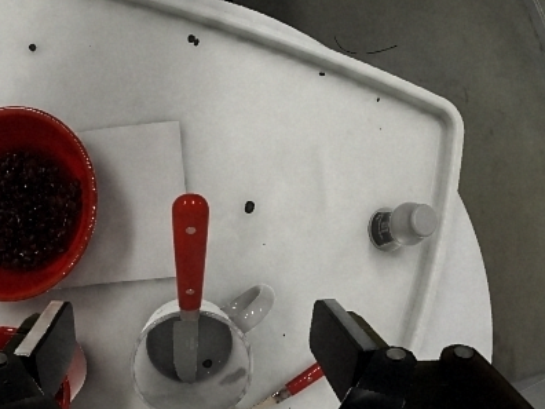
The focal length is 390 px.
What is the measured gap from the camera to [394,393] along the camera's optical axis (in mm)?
80

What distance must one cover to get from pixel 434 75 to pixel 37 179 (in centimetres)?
140.9

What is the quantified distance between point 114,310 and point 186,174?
5.54 inches

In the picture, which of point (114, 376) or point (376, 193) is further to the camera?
point (376, 193)

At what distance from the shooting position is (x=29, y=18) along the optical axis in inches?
13.09

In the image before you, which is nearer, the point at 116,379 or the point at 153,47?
the point at 116,379

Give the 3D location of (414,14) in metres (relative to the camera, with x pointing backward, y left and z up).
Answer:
(-1.379, -0.615, 0.724)

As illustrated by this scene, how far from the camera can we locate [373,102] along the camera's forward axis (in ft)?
1.331

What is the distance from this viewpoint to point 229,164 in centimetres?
35.9

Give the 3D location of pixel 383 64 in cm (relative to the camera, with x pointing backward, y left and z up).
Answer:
(-129.3, -41.4, 47.8)

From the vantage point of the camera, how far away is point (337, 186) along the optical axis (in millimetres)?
380

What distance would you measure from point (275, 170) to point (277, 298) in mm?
119

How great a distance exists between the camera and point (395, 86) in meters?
0.390

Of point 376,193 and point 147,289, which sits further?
point 376,193

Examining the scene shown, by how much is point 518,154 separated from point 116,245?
1582 mm

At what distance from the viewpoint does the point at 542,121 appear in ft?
4.792

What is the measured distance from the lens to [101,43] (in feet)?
1.141
